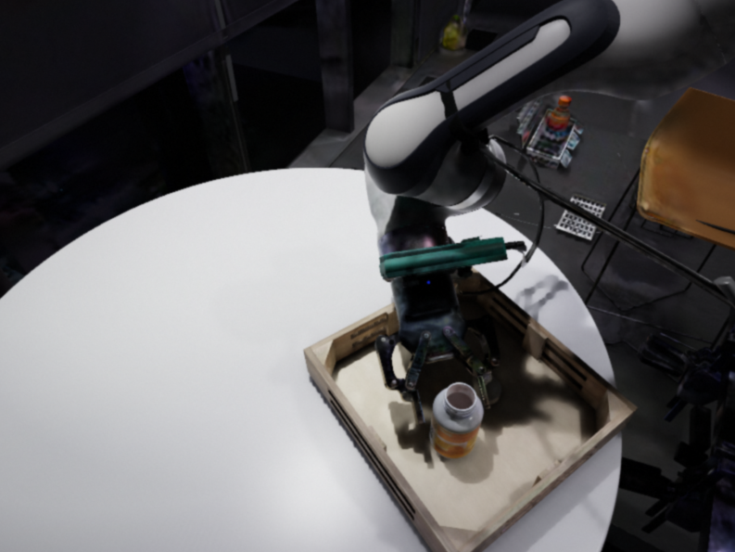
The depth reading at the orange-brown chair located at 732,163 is 60 inches.
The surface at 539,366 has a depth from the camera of 26 inches.
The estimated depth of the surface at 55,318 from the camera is 29 inches.
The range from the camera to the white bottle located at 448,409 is 20 inches.
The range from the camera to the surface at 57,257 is 33 inches.
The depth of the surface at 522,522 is 20 inches.
